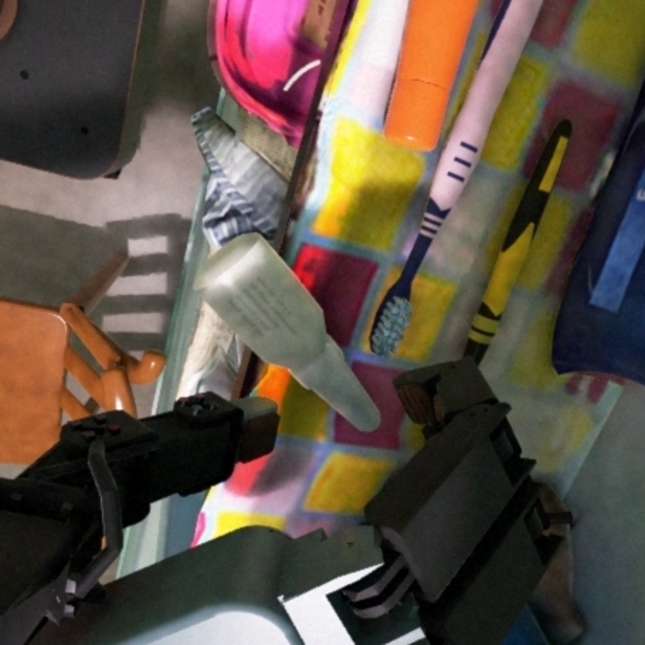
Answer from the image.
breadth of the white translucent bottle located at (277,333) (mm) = 29
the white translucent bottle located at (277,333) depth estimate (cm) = 19.2
